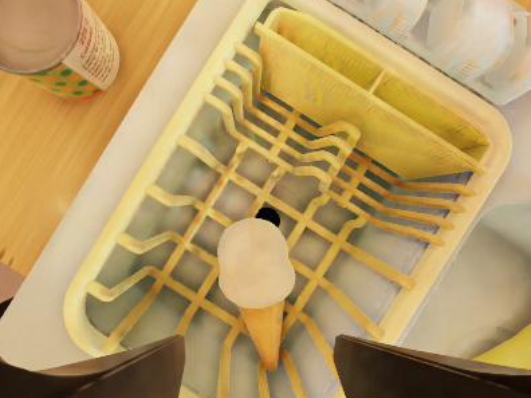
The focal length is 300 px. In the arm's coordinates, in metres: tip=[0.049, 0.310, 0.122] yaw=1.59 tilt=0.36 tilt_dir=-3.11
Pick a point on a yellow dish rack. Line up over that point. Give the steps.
Yellow dish rack: at (441, 113)
Spot straight below the gripper: (254, 306)
Error right in the image ~ 0.082 m
Error up in the image ~ 0.090 m
Image right, in the arm's axes = (cos(yaw), sin(yaw)) = (cos(1.59), sin(1.59)) = (-0.019, 1.000)
Image up, in the arm's axes = (-sin(yaw), cos(yaw)) = (-1.000, -0.019)
Move = error right * image right + error up * image up = 0.082 * (-0.019, 1.000) + 0.090 * (-1.000, -0.019) = (-0.092, 0.080) m
Target = tip + move = (0.049, 0.310) + (-0.092, 0.080) = (-0.043, 0.390) m
Distance to move = sqrt((-0.092)**2 + 0.080**2) = 0.122 m
Lined up already (within 0.02 m)? 0.122 >= 0.02, so no
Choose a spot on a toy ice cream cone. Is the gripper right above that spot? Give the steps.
Toy ice cream cone: at (244, 252)
Spot straight below the gripper: (254, 306)
Error right in the image ~ -0.004 m
Error up in the image ~ 0.027 m
Image right, in the arm's axes = (cos(yaw), sin(yaw)) = (cos(1.59), sin(1.59)) = (-0.019, 1.000)
Image up, in the arm's axes = (-sin(yaw), cos(yaw)) = (-1.000, -0.019)
Move = error right * image right + error up * image up = -0.004 * (-0.019, 1.000) + 0.027 * (-1.000, -0.019) = (-0.027, -0.005) m
Target = tip + move = (0.049, 0.310) + (-0.027, -0.005) = (0.022, 0.305) m
Distance to move = sqrt((-0.027)**2 + (-0.005)**2) = 0.027 m
Lined up (within 0.02 m)? 0.027 >= 0.02, so no
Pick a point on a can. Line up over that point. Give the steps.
Can: at (44, 4)
Spot straight below the gripper: (254, 306)
Error right in the image ~ -0.117 m
Error up in the image ~ 0.162 m
Image right, in the arm's axes = (cos(yaw), sin(yaw)) = (cos(1.59), sin(1.59)) = (-0.019, 1.000)
Image up, in the arm's axes = (-sin(yaw), cos(yaw)) = (-1.000, -0.019)
Move = error right * image right + error up * image up = -0.117 * (-0.019, 1.000) + 0.162 * (-1.000, -0.019) = (-0.160, -0.120) m
Target = tip + move = (0.049, 0.310) + (-0.160, -0.120) = (-0.111, 0.190) m
Distance to move = sqrt((-0.160)**2 + (-0.120)**2) = 0.200 m
Lined up already (within 0.02 m)? 0.200 >= 0.02, so no
